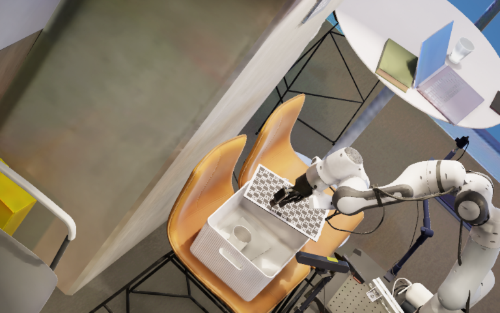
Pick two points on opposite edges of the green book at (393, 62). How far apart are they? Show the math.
True size ≈ 15.3 cm
Opposite edges: (380, 54), (413, 76)
Size in pixels = √((413 − 380)² + (76 − 54)²) = 40 px
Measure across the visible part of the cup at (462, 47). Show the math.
True size ≈ 11.7 cm
Opposite edges: (450, 60), (470, 40)
Size in pixels = √((470 − 450)² + (60 − 40)²) = 28 px
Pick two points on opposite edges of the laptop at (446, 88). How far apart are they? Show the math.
True size ≈ 35.7 cm
Opposite edges: (427, 37), (459, 121)
Size in pixels = √((459 − 427)² + (121 − 37)²) = 90 px
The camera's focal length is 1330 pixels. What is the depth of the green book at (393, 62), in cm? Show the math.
Depth = focal length × true size / size in pixels = 1330 × 15.3 / 40 = 508.7 cm
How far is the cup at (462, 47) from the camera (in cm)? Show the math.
Depth = focal length × true size / size in pixels = 1330 × 11.7 / 28 = 555.7 cm
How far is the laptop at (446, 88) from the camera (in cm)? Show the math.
Depth = focal length × true size / size in pixels = 1330 × 35.7 / 90 = 527.6 cm
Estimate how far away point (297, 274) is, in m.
4.688
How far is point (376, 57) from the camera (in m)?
5.235
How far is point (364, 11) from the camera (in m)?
5.418
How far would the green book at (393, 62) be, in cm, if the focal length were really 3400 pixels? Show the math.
Depth = focal length × true size / size in pixels = 3400 × 15.3 / 40 = 1300.5 cm
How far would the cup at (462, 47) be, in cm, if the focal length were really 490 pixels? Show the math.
Depth = focal length × true size / size in pixels = 490 × 11.7 / 28 = 204.8 cm
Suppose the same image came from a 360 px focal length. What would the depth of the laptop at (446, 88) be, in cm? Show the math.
Depth = focal length × true size / size in pixels = 360 × 35.7 / 90 = 142.8 cm
